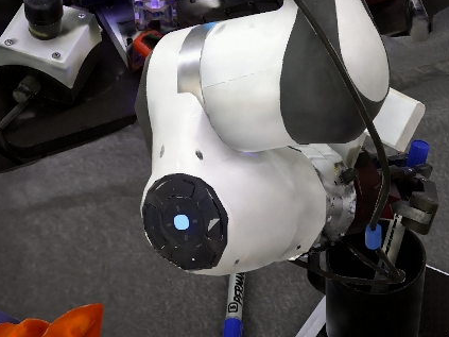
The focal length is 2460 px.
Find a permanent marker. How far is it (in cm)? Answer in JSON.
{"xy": [231, 313], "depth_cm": 212.3}
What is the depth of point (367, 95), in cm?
169.7
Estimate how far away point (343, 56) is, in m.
1.683
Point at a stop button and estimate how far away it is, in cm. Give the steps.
Location: (31, 48)
Endpoints: (20, 103), (70, 7)
Apparent size = √((70 - 20)² + (103 - 7)²) = 108 px
Physical size ≈ 10.6 cm
Distance = focal length × physical size / apparent size = 2460 × 10.6 / 108 = 241.4 cm
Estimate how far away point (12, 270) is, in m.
2.174
